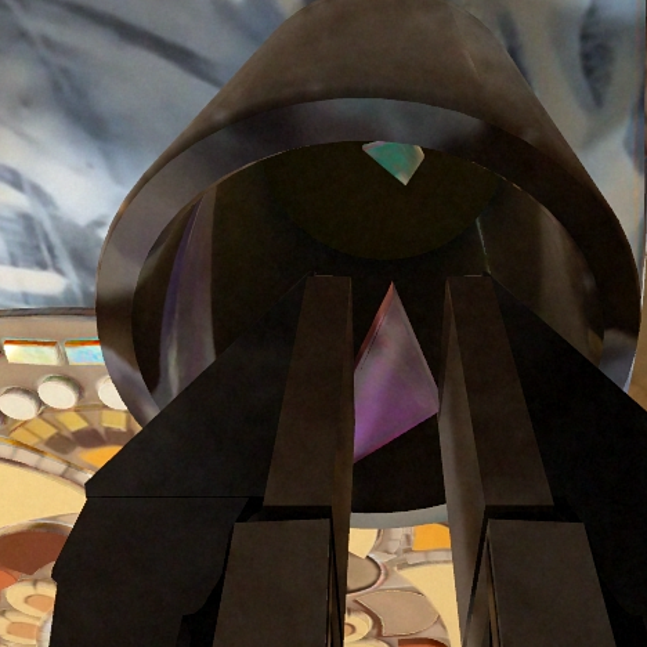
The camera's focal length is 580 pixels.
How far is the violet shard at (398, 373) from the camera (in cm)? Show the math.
Real size ≈ 1.2 cm
Endpoints: (354, 373), (431, 374)
Apparent size = √((431 − 354)² + (374 − 373)²) = 77 px
Depth = focal length × real size / apparent size = 580 × 1.2 / 77 = 9.0 cm
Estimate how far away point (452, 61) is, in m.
0.083
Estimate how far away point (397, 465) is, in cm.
11.6
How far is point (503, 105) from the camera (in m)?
0.073
